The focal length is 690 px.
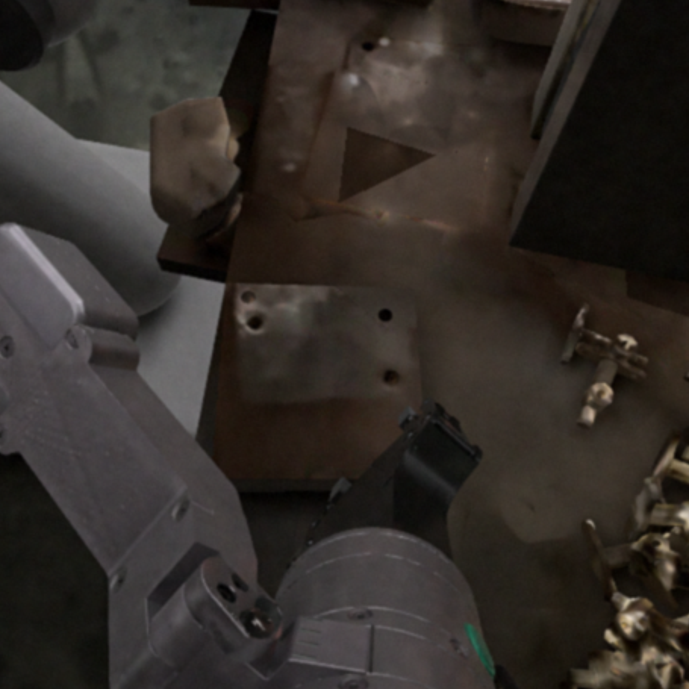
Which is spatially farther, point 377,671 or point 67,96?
point 67,96

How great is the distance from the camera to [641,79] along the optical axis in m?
0.323

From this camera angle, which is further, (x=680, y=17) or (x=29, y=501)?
(x=29, y=501)

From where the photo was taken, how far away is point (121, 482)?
0.507 feet

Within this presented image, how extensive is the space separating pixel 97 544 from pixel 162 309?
87.5 centimetres

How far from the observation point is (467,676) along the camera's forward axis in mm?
134

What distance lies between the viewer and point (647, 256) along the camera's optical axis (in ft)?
1.458

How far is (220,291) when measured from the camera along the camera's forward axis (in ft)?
3.327

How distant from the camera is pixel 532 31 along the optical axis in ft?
1.721

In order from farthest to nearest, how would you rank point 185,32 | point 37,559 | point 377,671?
point 185,32 > point 37,559 > point 377,671

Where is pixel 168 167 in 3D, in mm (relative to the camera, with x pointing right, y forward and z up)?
(-128, 509, 129)

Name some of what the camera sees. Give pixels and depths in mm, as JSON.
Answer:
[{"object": "metal fitting", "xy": [626, 350], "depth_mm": 418}]

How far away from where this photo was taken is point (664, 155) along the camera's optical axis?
0.362 metres

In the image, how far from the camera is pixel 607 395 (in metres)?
0.406

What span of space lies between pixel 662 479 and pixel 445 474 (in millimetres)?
199

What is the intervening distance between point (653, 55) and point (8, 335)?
29.1cm

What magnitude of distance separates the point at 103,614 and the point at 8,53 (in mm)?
871

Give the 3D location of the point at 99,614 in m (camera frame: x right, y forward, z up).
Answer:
(-0.387, 1.100, -0.425)
